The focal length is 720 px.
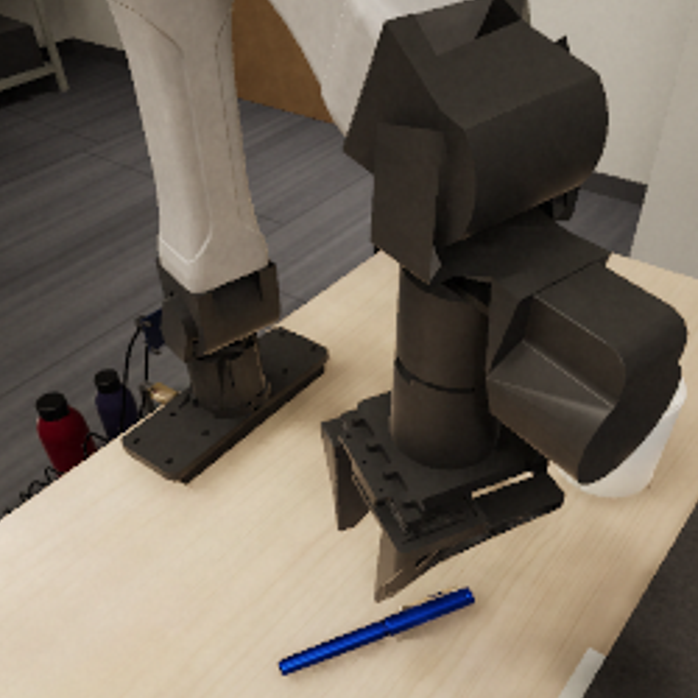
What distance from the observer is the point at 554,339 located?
25.8 cm

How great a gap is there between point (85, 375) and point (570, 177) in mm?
1809

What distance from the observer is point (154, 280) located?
7.426 ft

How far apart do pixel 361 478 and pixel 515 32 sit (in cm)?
20.9

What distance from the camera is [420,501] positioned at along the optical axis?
1.113 ft

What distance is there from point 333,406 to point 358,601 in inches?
8.22

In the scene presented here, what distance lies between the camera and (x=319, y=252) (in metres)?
2.36

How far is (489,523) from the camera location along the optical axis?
1.171ft

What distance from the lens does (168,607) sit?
0.49 m

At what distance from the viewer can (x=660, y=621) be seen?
1.497ft

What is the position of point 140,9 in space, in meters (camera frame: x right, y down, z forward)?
(-0.107, -0.171, 0.402)

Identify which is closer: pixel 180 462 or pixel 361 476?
pixel 361 476

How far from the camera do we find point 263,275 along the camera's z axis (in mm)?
534

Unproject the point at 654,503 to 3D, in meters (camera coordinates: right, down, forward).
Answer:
(0.239, 0.122, 0.544)

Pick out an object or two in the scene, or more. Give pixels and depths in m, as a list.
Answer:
- blue pen [294,663]: 0.438 m

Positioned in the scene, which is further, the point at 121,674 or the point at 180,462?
the point at 180,462

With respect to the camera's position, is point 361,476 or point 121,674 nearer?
point 361,476

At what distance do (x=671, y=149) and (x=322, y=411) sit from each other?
1.64 metres
